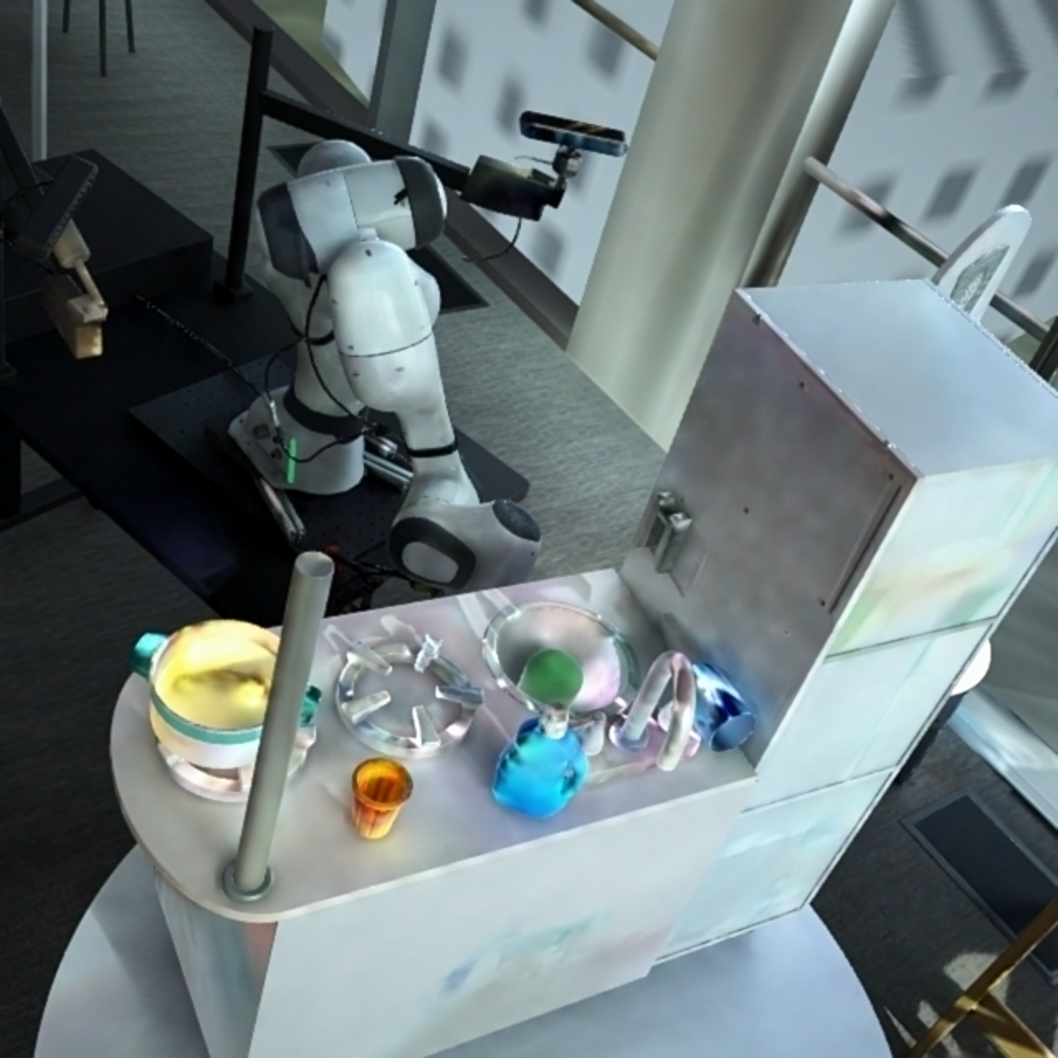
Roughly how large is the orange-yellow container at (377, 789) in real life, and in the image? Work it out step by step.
Physical size: about 6.7 cm
Edges: (382, 757), (382, 834)
Apparent size = 834 - 757 = 77 px
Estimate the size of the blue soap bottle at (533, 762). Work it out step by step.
Physical size: about 7.4 cm
Edges: (504, 748), (580, 786)
Apparent size = sqrt((580 - 504)^2 + (786 - 748)^2) = 85 px
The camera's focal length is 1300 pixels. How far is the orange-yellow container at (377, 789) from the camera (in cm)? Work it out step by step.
Distance from the camera = focal length * physical size / apparent size = 1300 * 6.7 / 77 = 113.1 cm
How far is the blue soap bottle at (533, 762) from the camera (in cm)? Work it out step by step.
Distance from the camera = focal length * physical size / apparent size = 1300 * 7.4 / 85 = 113.2 cm
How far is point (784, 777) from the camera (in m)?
1.35
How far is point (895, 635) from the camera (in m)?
1.24
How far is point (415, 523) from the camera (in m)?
1.55
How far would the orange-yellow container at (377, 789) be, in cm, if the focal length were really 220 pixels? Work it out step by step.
Distance from the camera = focal length * physical size / apparent size = 220 * 6.7 / 77 = 19.1 cm
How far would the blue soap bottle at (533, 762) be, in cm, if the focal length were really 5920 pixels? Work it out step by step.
Distance from the camera = focal length * physical size / apparent size = 5920 * 7.4 / 85 = 515.4 cm
